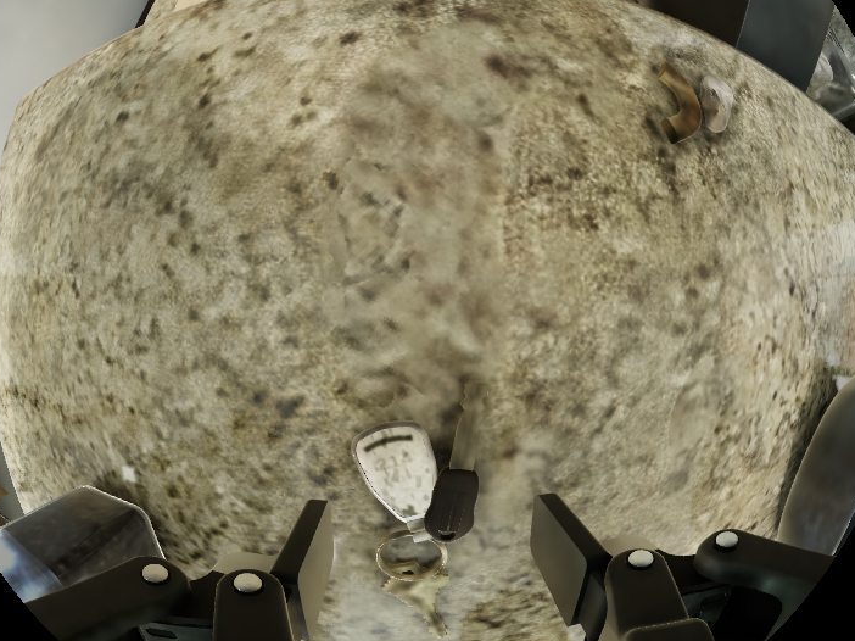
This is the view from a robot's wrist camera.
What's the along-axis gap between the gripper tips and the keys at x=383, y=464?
Approx. 1.4 cm.
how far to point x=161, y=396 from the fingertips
10.9 cm from the fingertips.
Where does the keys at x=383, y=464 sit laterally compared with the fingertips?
Estimate: 1.6 cm left.
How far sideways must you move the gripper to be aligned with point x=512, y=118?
It's 2.8 cm right.
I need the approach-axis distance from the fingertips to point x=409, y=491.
Estimated 1.4 cm.
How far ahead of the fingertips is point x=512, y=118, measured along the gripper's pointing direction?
Point x=512, y=118: 0.5 cm.
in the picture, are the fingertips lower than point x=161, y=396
Yes.
